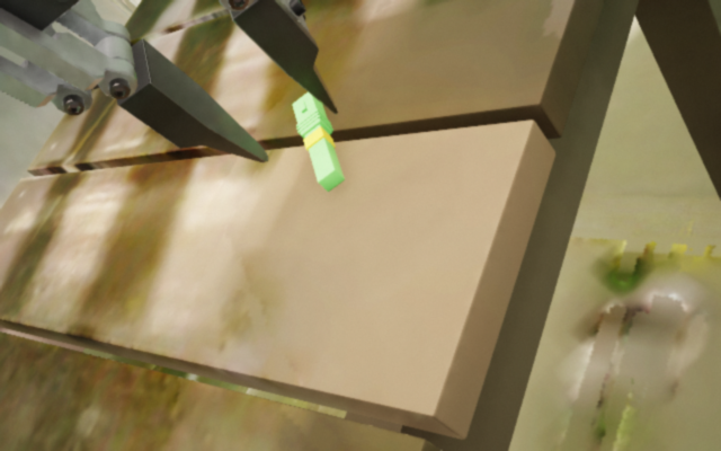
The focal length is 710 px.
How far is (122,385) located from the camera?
241 mm

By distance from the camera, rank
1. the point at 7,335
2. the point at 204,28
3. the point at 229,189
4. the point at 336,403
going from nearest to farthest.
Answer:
the point at 336,403
the point at 229,189
the point at 7,335
the point at 204,28

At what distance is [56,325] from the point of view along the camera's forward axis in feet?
0.964

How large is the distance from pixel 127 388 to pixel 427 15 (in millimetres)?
167

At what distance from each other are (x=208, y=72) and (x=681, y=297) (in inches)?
14.41

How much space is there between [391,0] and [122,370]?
0.561 ft

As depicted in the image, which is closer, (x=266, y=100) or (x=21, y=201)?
(x=266, y=100)

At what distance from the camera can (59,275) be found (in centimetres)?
31.9

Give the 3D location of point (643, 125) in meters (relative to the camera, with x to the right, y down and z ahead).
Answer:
(0.245, -0.086, 0.614)

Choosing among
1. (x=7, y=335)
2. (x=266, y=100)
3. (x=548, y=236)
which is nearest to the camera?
(x=548, y=236)

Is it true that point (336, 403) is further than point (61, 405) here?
No

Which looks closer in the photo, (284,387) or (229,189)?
(284,387)

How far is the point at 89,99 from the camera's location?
19.7 centimetres

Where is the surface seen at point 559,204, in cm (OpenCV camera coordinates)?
(6.9, -0.7, 24.8)

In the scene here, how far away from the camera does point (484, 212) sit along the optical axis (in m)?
0.186

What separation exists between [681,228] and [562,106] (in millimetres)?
381

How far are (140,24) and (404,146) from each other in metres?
0.300

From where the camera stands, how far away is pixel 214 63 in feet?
1.144

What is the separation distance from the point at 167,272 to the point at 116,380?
0.043 meters

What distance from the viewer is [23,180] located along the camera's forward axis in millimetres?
422

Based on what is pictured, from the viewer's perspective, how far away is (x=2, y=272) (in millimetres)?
361

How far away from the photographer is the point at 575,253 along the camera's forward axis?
583 millimetres

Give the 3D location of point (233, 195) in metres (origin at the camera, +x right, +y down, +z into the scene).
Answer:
(-0.048, -0.011, 0.268)
